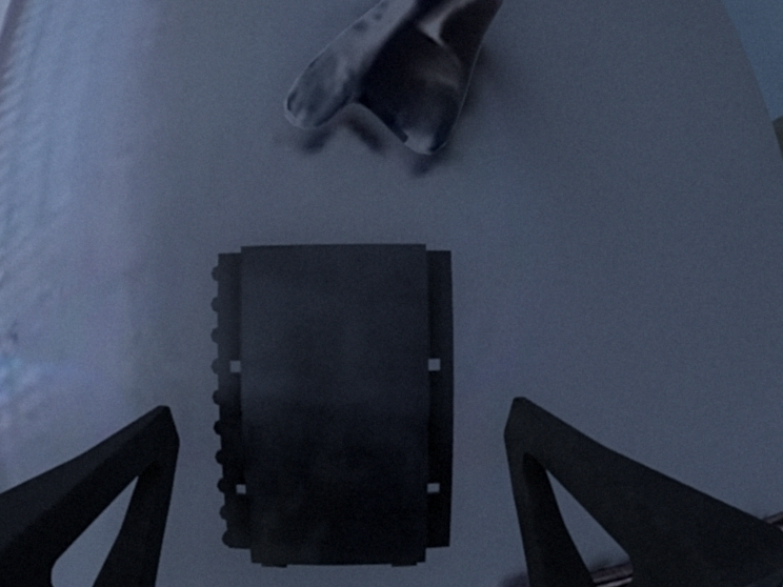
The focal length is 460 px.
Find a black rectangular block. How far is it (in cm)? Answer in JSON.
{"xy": [356, 328], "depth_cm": 11.9}
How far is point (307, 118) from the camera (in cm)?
12.2
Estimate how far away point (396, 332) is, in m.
0.119
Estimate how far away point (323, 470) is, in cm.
11.7
